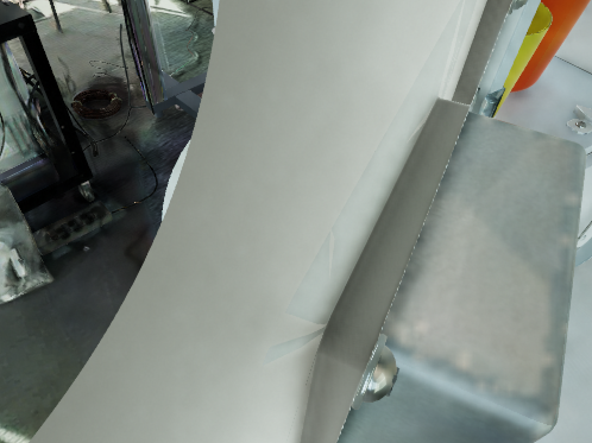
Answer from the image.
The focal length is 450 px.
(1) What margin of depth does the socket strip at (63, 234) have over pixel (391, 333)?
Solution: 60.6 in
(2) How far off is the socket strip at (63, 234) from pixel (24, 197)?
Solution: 7.2 in
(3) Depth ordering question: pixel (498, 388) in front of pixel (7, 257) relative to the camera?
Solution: yes
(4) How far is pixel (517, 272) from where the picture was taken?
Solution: 3.7 in
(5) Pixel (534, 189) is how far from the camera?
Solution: 4.3 in
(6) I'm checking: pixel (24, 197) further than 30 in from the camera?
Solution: yes
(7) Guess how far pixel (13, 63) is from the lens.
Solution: 55.0 in
